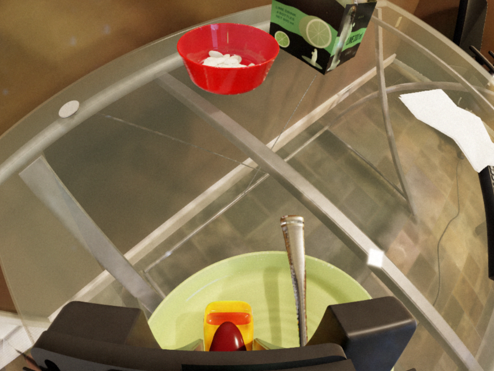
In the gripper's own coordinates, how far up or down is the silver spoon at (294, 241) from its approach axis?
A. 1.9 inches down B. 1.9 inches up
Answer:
B
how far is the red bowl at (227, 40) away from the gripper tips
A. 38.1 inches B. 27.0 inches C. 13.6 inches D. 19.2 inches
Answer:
C
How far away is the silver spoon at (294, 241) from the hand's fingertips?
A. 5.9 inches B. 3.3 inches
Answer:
B
